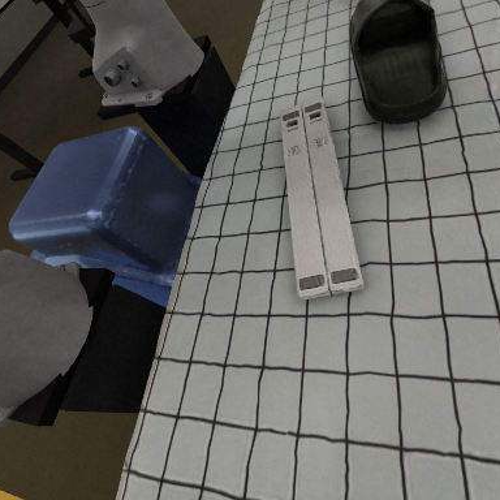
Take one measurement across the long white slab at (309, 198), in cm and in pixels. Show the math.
Real size ≈ 5.7 cm
Edges: (289, 203), (343, 192)
Size in pixels = √((343 - 289)² + (203 - 192)²) = 55 px
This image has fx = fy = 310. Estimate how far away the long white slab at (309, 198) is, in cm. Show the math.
Distance = focal length × real size / size in pixels = 310 × 5.7 / 55 = 32.1 cm
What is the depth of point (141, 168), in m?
0.492
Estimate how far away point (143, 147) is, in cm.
50.0
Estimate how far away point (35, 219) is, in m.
0.456
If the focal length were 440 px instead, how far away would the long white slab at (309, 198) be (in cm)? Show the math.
Distance = focal length × real size / size in pixels = 440 × 5.7 / 55 = 45.6 cm
